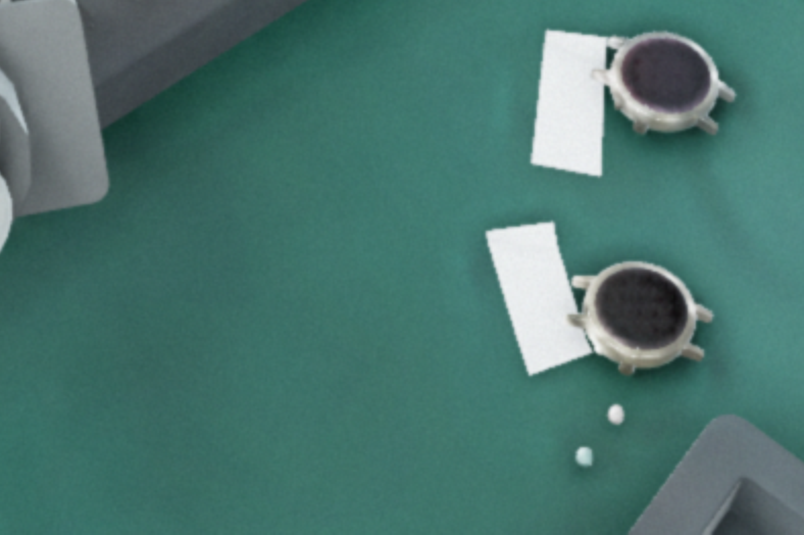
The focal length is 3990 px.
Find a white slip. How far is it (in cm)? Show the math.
Location: (570, 135)
Edges: (539, 99), (604, 106)
Size in the image = √((604 - 539)² + (106 - 99)²) = 65 px
Real size ≈ 2.4 cm
Distance = focal length · real size / size in the image = 3990 · 2.4 / 65 = 147.3 cm
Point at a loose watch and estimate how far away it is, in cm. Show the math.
Location: (662, 66)
Edges: (601, 83), (722, 83)
Size in the image = 722 - 601 = 121 px
Real size ≈ 4.5 cm
Distance = focal length · real size / size in the image = 3990 · 4.5 / 121 = 148.4 cm
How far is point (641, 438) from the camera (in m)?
1.410
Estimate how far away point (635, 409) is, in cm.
141.6
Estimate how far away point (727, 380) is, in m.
1.426
